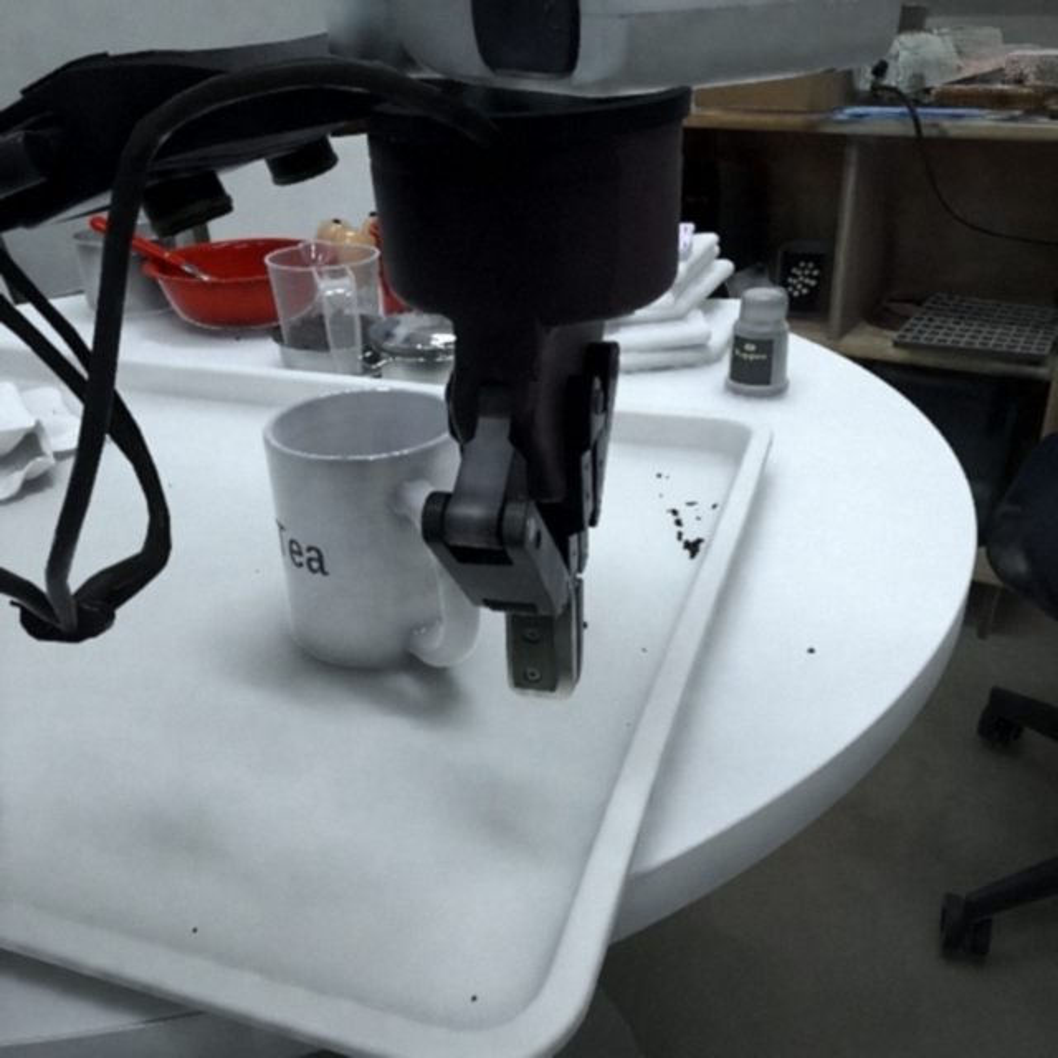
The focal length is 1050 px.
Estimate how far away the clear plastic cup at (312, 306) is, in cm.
76.2
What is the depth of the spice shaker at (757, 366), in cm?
70.9
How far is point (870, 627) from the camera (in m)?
0.466
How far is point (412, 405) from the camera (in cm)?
46.2
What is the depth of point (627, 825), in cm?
31.7
